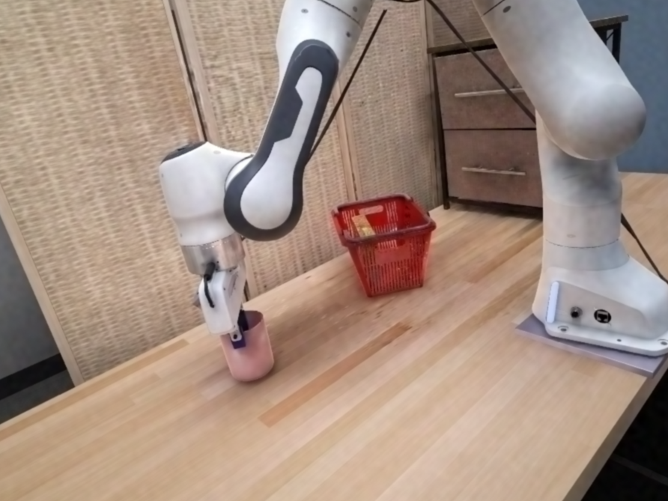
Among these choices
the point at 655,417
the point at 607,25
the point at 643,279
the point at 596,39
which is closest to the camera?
the point at 596,39

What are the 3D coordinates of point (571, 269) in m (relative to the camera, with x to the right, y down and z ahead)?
(0.368, 0.030, 0.724)

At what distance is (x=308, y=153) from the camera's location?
1.959ft

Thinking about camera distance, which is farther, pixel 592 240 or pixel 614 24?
pixel 614 24

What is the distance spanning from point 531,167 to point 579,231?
56.7 centimetres

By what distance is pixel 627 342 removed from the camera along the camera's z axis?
0.687 metres

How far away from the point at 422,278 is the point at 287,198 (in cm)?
49.6

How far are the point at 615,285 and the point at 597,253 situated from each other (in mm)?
53

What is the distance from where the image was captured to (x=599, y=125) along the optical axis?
1.867 feet

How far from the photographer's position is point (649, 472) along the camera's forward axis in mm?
1372

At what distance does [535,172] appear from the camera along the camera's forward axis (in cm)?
121.1

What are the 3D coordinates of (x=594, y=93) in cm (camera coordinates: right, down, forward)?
(31.8, -19.1, 57.0)

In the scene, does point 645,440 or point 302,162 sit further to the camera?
point 645,440

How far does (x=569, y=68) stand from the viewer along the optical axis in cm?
59.8

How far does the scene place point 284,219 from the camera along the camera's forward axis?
0.599 m

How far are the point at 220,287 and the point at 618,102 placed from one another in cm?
55.3

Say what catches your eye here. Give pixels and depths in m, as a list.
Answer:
- red shopping basket (405, 210): 1.174 m

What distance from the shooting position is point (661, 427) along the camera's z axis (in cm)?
129.0
